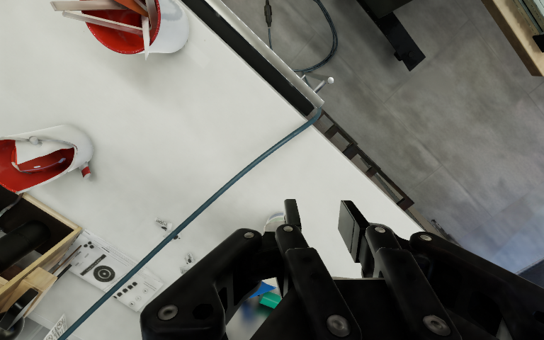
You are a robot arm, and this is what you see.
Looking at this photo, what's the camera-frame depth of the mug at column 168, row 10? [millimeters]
Roughly 312 millimeters from the viewpoint.
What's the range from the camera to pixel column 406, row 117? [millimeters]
That's 1266 millimeters.
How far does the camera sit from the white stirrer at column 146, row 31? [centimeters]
30 centimeters, roughly.
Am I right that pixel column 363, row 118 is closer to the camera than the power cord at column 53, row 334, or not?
no
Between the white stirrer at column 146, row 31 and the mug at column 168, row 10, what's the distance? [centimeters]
Just about 4 centimeters.
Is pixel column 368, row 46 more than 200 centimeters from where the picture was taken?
no
